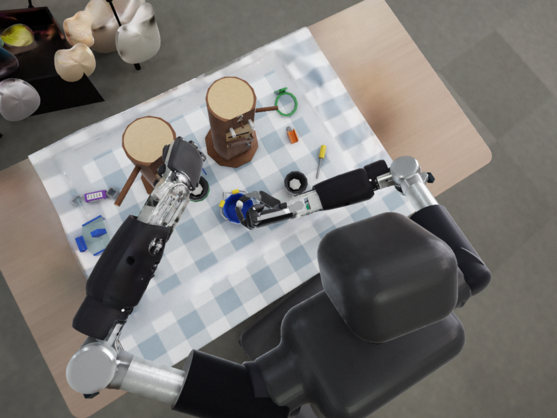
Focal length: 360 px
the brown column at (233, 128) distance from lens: 820 mm
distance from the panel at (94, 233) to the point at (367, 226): 695 mm
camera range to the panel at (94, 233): 880 mm
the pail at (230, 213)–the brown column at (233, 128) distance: 259 mm
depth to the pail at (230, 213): 987 mm
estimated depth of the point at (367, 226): 485 mm
